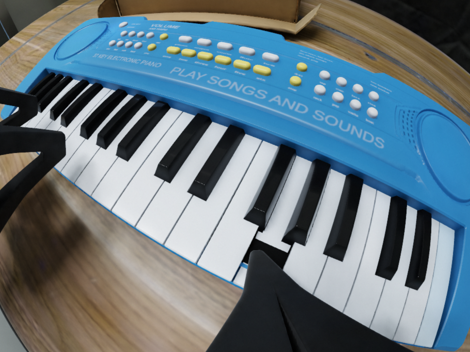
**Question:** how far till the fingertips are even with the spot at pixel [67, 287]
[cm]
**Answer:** 0.6 centimetres ahead.

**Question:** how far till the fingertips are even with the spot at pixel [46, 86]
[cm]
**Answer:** 10.1 centimetres ahead.

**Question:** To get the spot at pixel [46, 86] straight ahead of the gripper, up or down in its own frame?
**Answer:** To aim directly at the spot at pixel [46, 86], the end effector must shift, in its own frame, up.

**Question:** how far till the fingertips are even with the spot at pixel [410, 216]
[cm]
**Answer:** 0.8 centimetres ahead.

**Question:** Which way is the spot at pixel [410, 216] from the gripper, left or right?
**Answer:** Confirmed: right.

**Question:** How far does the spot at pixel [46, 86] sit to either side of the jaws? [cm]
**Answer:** 17.4 centimetres left to line up with the spot at pixel [46, 86].

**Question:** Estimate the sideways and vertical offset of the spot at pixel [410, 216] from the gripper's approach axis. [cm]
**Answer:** The in-plane displacement from the gripper axis to the spot at pixel [410, 216] amounts to 8.4 centimetres right and 1.1 centimetres up.

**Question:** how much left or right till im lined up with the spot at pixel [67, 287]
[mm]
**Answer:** It comes to 111 millimetres left.

